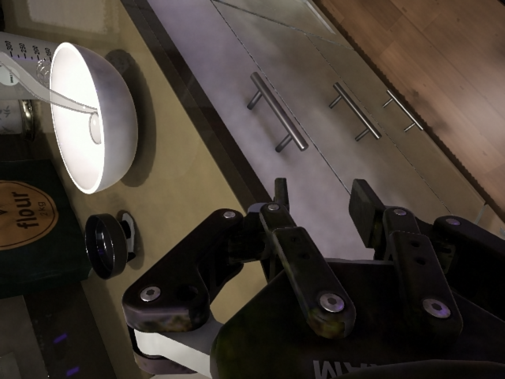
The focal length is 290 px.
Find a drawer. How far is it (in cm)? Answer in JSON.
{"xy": [333, 105], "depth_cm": 54.0}
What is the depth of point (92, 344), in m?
0.649
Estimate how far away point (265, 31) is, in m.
0.584
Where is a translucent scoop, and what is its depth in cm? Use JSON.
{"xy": [45, 92], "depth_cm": 31.8}
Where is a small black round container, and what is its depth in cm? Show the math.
Position in the image: (117, 251)
Opposite edges: (109, 214), (111, 277)
Size in the image = √((111 - 109)² + (277 - 214)²) = 63 px
Real size ≈ 8.7 cm
Distance = focal length × real size / size in the image = 290 × 8.7 / 63 = 40.0 cm
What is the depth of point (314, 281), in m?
0.079
